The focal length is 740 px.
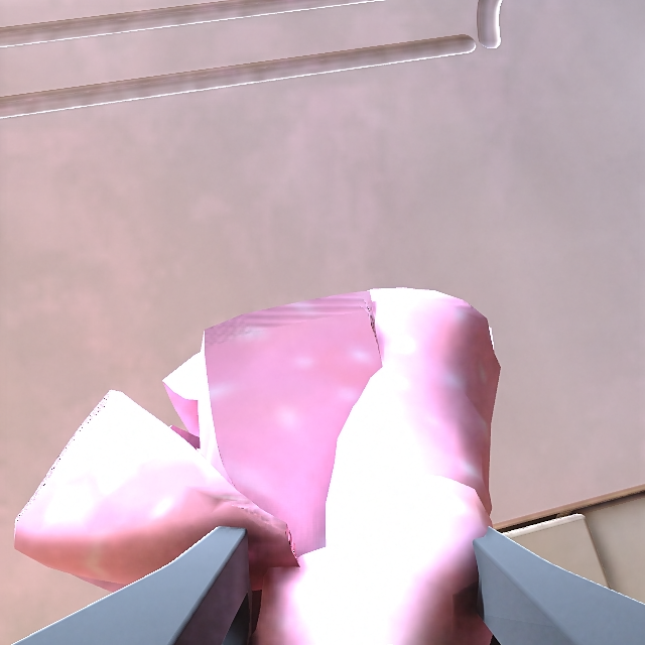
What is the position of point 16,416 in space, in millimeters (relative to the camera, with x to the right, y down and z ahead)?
(-137, 42, 330)

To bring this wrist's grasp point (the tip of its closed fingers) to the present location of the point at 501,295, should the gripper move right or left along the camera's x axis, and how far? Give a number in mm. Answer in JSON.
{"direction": "right", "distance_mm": 87}

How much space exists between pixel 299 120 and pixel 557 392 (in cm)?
19.6

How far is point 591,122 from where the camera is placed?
1.378 ft

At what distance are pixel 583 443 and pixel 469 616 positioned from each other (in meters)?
0.275

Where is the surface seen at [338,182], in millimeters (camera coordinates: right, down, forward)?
(8, -74, 389)

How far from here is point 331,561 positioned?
4.19 inches

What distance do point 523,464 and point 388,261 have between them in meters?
0.119

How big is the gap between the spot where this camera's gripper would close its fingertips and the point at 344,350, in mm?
33

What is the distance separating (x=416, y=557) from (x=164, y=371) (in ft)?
0.854

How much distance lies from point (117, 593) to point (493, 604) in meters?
0.046

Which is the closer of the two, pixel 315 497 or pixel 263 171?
pixel 315 497

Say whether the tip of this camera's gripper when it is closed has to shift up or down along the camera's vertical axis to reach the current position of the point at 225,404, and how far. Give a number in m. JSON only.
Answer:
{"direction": "up", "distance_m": 0.024}

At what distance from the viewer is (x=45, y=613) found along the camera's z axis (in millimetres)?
304

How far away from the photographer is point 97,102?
392 millimetres

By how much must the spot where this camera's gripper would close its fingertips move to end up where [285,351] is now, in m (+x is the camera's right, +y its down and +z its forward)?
(-0.011, -0.033, 0.002)

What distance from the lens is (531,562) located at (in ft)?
0.300

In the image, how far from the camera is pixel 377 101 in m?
0.409

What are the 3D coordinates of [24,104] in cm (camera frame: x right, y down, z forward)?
(-15.7, -11.5, 38.7)

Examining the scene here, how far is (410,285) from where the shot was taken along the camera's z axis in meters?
0.373

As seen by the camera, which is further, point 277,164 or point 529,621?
point 277,164

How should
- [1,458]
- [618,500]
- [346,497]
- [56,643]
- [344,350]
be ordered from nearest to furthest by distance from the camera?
[56,643] → [346,497] → [344,350] → [1,458] → [618,500]

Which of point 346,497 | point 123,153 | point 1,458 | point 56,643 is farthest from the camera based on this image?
point 123,153

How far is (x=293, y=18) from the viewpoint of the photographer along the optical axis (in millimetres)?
423

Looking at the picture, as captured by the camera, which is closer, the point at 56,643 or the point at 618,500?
the point at 56,643

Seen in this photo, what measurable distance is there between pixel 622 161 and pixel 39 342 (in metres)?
0.323

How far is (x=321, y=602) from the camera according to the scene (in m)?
0.102
